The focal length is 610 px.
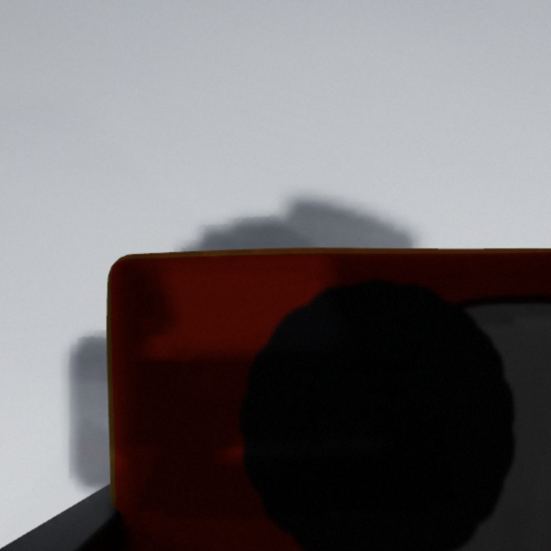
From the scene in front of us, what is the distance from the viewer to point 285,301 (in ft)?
0.286

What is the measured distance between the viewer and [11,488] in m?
0.284

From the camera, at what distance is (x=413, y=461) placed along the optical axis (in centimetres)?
8.0

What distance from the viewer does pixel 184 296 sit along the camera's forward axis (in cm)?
8.8

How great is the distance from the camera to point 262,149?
33.5 centimetres

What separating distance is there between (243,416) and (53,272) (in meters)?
0.260

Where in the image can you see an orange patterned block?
(306,451)

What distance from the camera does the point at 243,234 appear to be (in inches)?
12.61

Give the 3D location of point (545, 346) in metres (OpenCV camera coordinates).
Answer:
(0.039, 0.011, 0.085)

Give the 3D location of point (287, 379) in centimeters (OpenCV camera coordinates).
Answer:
(0.2, 1.5, 8.4)

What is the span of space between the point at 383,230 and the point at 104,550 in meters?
0.261

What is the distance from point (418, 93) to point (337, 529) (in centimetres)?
30.2

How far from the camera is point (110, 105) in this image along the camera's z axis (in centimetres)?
34.7

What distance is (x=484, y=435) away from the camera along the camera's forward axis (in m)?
0.081
